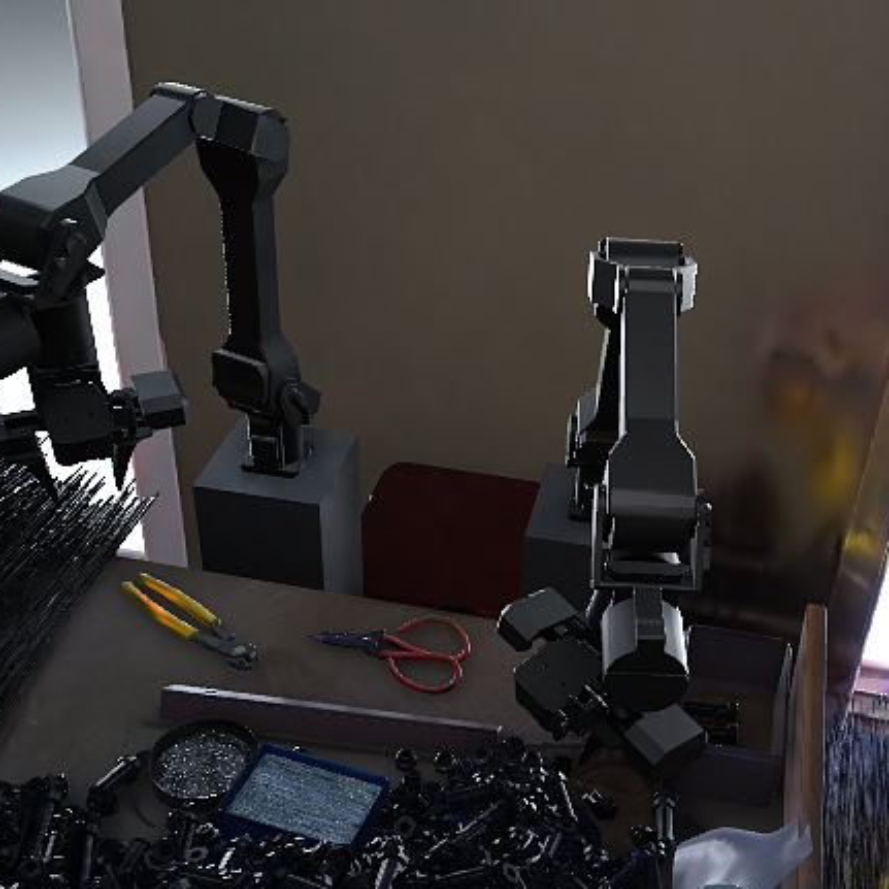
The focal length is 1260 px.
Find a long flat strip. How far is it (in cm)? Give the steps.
Position in the image: (382, 725)
Opposite edges: (161, 700), (496, 743)
Size in the image = √((496 − 161)² + (743 − 700)²) = 338 px
Physical size ≈ 28.6 cm
Distance = focal length × physical size ÷ size in the image = 1260 × 28.6 ÷ 338 = 106.6 cm
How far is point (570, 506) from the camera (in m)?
1.34
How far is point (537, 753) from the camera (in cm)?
104.4
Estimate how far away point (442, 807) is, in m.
0.98
